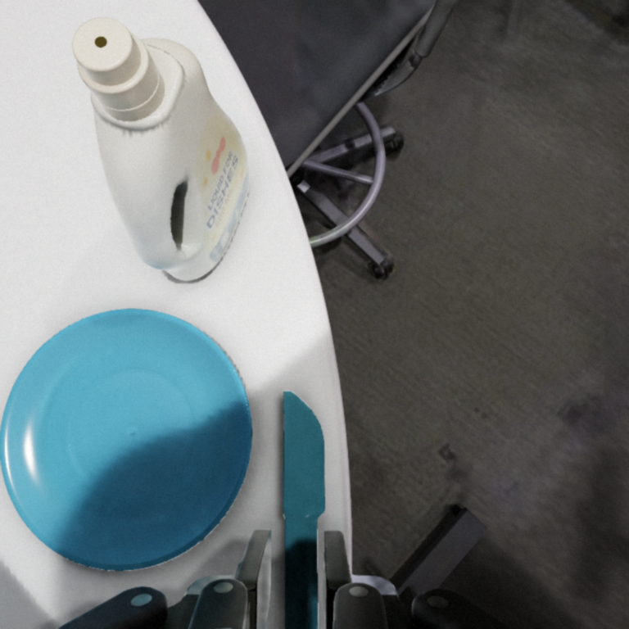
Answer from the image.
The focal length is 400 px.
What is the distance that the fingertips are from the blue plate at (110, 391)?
Approx. 0.097 meters
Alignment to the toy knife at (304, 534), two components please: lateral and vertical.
Right: 0.002 meters / up: 0.002 meters
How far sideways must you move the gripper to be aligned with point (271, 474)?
Left: 0.011 meters
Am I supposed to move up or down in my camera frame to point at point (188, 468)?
Up
